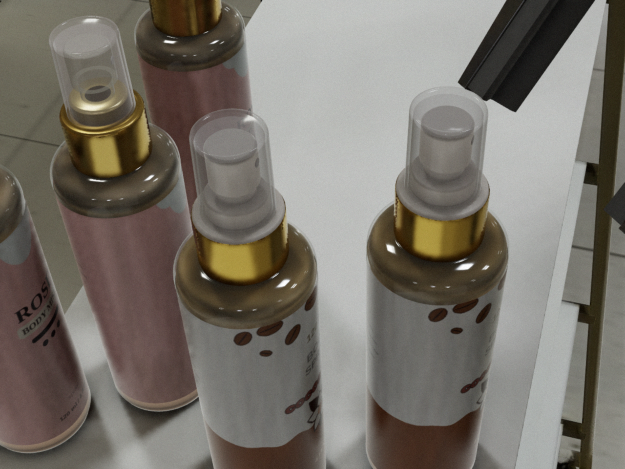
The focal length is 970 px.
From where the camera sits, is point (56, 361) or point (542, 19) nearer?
point (542, 19)

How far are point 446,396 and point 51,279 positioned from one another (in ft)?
0.46

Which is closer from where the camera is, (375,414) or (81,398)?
(375,414)

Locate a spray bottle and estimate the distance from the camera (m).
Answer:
(454, 296), 0.272 m

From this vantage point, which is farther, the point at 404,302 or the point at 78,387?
the point at 78,387

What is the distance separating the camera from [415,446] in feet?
1.08

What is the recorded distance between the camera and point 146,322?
0.34 meters

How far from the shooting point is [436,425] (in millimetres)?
318

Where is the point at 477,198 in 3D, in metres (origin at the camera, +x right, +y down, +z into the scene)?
(0.045, -0.010, 0.265)

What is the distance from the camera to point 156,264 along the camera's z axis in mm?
324

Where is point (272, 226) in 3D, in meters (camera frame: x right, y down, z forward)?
(-0.011, -0.002, 0.260)

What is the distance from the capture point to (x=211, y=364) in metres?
0.29

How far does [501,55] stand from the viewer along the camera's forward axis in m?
0.31

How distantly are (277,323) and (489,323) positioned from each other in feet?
0.21

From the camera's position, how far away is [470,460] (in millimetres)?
350

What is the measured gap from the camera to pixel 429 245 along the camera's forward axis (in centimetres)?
26.9

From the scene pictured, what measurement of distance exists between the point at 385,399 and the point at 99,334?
11.4 cm

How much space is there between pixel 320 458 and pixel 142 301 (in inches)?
3.32
